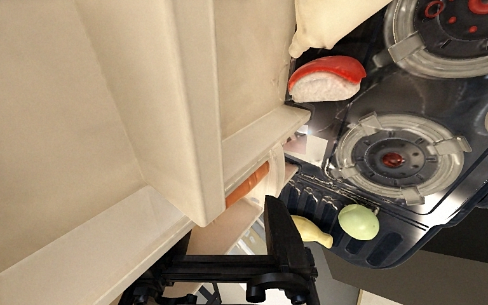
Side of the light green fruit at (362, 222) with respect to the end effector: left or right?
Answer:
With respect to the fingers, the light green fruit at (362, 222) is located on the right.
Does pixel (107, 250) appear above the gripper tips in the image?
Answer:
No.
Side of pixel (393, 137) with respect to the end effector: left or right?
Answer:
With respect to the fingers, pixel (393, 137) is located on the right.
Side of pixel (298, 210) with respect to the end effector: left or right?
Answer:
With respect to the fingers, pixel (298, 210) is located on the right.
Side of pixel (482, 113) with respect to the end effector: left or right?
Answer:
With respect to the fingers, pixel (482, 113) is located on the right.
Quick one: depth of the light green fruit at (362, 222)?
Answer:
The picture puts the light green fruit at (362, 222) at a depth of 0.184 meters.
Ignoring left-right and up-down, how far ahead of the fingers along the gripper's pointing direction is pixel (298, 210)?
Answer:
Counting only the direction the gripper points, pixel (298, 210) is ahead of the jaw tips by 0.084 meters.
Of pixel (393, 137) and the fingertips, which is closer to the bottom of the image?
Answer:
The fingertips are closer to the bottom edge than pixel (393, 137).
